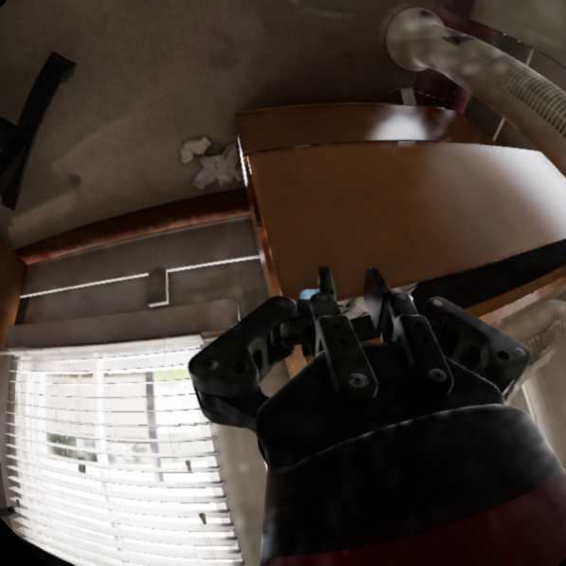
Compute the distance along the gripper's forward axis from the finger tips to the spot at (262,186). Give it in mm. That'd be 143 mm.
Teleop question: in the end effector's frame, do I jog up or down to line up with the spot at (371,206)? For pointing at the spot at (371,206), the required vertical shift in the gripper's frame is up.
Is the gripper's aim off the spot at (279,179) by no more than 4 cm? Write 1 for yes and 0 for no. 0
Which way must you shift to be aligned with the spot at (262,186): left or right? Left, I think.
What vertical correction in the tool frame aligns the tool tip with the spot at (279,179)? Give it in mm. The TCP, moving up or down in the end effector's frame to center on the spot at (279,179), needs to go 51 mm up.
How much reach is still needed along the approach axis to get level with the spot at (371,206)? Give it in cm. About 12.0 cm along the axis.
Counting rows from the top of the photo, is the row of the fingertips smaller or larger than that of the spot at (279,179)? The row number is larger for the fingertips.
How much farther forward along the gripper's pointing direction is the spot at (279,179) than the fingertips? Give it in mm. 153 mm from the fingertips.
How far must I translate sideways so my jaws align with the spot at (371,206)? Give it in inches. For the spot at (371,206): 1.7 in to the right.
